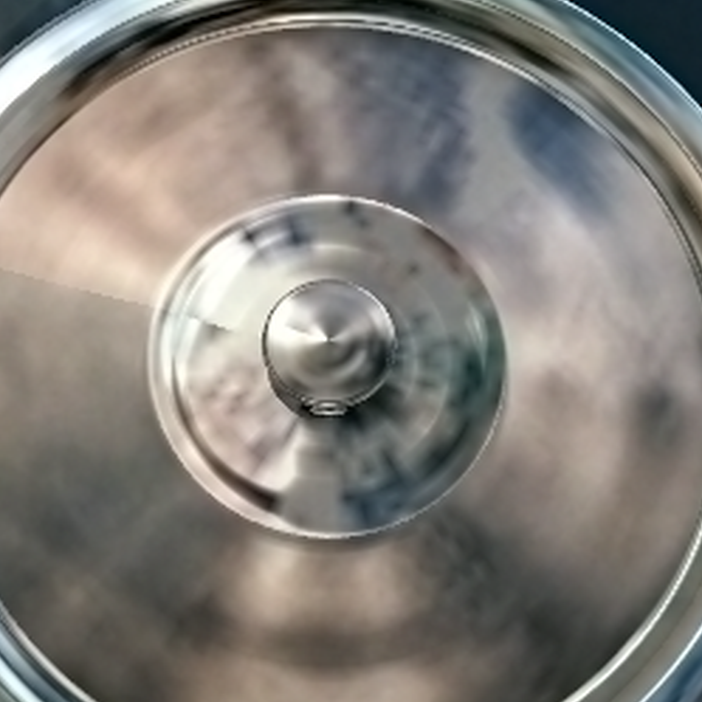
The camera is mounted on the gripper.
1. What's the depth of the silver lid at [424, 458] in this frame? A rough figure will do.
12 centimeters
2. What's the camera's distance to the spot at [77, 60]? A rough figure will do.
13 centimeters
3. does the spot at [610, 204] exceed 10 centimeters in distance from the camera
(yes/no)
yes
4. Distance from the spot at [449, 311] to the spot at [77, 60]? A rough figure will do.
5 centimeters
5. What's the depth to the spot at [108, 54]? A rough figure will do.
14 centimeters
